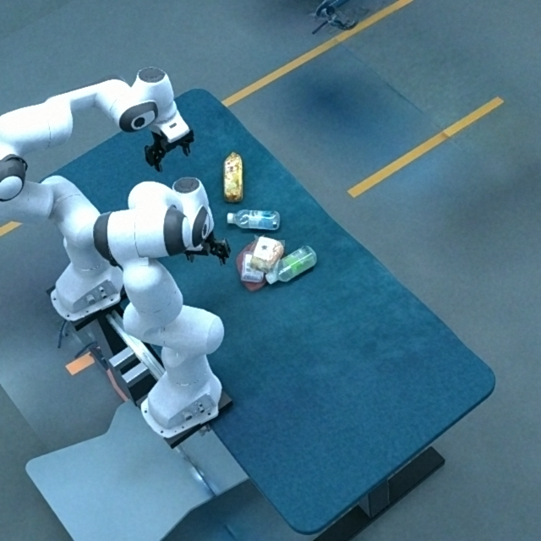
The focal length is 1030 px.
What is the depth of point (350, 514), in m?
3.28
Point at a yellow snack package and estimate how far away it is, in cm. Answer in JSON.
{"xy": [232, 173], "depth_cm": 323.5}
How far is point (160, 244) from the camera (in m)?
2.23
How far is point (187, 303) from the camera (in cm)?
299.4
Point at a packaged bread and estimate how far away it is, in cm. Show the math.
Position in the image: (262, 260)
Edge pixels: (258, 272), (268, 238)
Size in the image = √((268 - 258)² + (272 - 238)²) = 35 px
Actual size ≈ 10.2 cm
Depth = focal length × actual size / size in the image = 1030 × 10.2 / 35 = 300.2 cm
